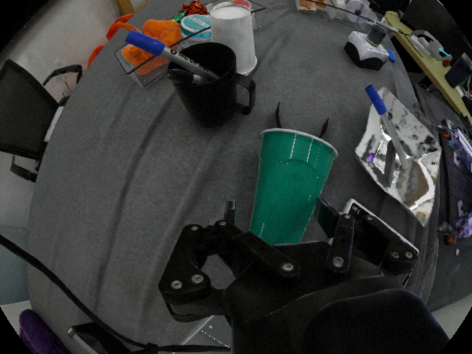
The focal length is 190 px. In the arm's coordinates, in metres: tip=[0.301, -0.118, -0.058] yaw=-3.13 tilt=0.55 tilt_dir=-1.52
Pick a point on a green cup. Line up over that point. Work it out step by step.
Green cup: pixel (292, 166)
Where the gripper would land: (275, 204)
Gap right in the picture ~ 0.016 m
Gap up in the picture ~ 0.035 m
Picture right, in the arm's axes = (cos(yaw), sin(yaw)) = (cos(-3.13), sin(-3.13)) = (-1.000, -0.012)
Picture up, in the arm's axes = (-sin(yaw), cos(yaw)) = (0.012, -1.000)
Move = gap right * picture right + gap up * picture up = 0.016 * (-1.000, -0.012) + 0.035 * (0.012, -1.000) = (-0.016, -0.035) m
Goal = tip + move = (0.301, -0.118) + (-0.016, -0.035) = (0.285, -0.153) m
Distance to move = sqrt((-0.016)**2 + (-0.035)**2) = 0.038 m
Lined up to begin with (within 0.02 m)? 0.038 >= 0.02, so no
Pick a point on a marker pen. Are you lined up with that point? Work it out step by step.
Marker pen: pixel (205, 74)
Where the gripper would land: (275, 204)
Gap right in the picture ~ -0.078 m
Gap up in the picture ~ 0.165 m
Picture right, in the arm's axes = (cos(yaw), sin(yaw)) = (cos(-3.13), sin(-3.13)) = (-1.000, -0.012)
Picture up, in the arm's axes = (-sin(yaw), cos(yaw)) = (0.012, -1.000)
Move = gap right * picture right + gap up * picture up = -0.078 * (-1.000, -0.012) + 0.165 * (0.012, -1.000) = (0.080, -0.164) m
Goal = tip + move = (0.301, -0.118) + (0.080, -0.164) = (0.381, -0.282) m
Distance to move = sqrt(0.080**2 + (-0.164)**2) = 0.182 m
Lined up (within 0.02 m)? 0.182 >= 0.02, so no
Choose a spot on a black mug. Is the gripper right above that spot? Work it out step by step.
Black mug: pixel (220, 95)
Where the gripper would land: (275, 204)
Gap right in the picture ~ -0.056 m
Gap up in the picture ~ 0.125 m
Picture right, in the arm's axes = (cos(yaw), sin(yaw)) = (cos(-3.13), sin(-3.13)) = (-1.000, -0.012)
Picture up, in the arm's axes = (-sin(yaw), cos(yaw)) = (0.012, -1.000)
Move = gap right * picture right + gap up * picture up = -0.056 * (-1.000, -0.012) + 0.125 * (0.012, -1.000) = (0.058, -0.124) m
Goal = tip + move = (0.301, -0.118) + (0.058, -0.124) = (0.359, -0.242) m
Distance to move = sqrt(0.058**2 + (-0.124)**2) = 0.137 m
Lined up (within 0.02 m)? 0.137 >= 0.02, so no
